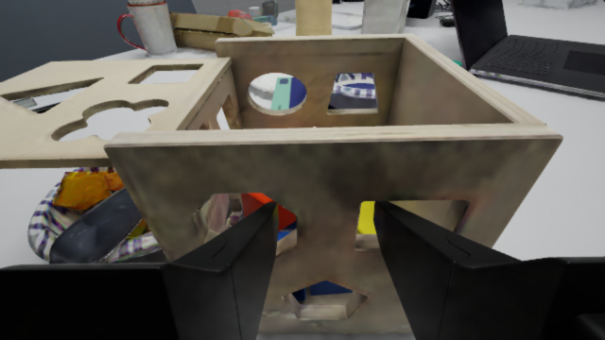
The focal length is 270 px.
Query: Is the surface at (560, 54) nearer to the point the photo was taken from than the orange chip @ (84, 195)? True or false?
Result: false
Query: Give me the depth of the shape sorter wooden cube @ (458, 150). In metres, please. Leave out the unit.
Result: 0.081
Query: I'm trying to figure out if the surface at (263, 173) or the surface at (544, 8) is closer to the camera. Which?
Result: surface at (263, 173)
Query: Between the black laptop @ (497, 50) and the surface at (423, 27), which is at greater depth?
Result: surface at (423, 27)
